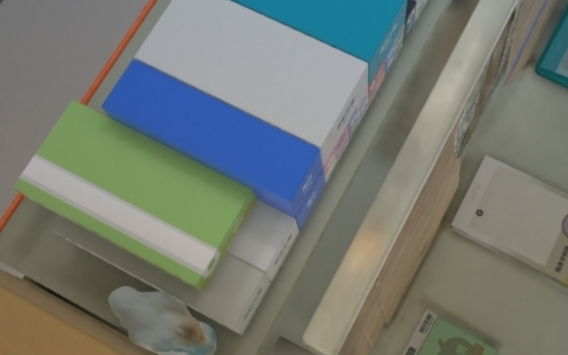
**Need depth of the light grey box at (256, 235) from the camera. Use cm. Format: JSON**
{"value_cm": 67.2}

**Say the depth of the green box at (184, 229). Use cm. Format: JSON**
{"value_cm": 65.1}

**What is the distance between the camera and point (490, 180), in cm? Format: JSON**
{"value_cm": 107.2}

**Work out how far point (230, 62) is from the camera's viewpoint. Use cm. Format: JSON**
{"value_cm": 67.2}

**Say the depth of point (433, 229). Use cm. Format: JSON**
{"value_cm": 102.0}

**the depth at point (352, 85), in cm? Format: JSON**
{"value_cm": 65.3}

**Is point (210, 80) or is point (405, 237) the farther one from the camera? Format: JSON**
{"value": "point (405, 237)"}

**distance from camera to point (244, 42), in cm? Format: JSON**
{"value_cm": 67.7}

